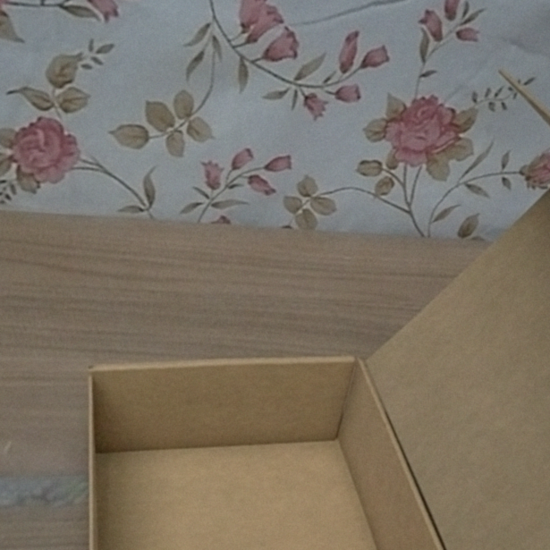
depth reading for the point at x=171, y=29 (metres): 0.51
dist the point at x=404, y=174 to the point at x=171, y=29 (metres): 0.22
3D distance between the point at x=397, y=46 and the point at x=217, y=537 (metres): 0.37
viewer distance to the point at x=236, y=368 (metres): 0.36
nearer of the point at x=404, y=174 and the point at x=352, y=344: point at x=352, y=344
the point at x=217, y=537 depth (metres): 0.34
camera-to-point at x=228, y=332 distance (metres): 0.48
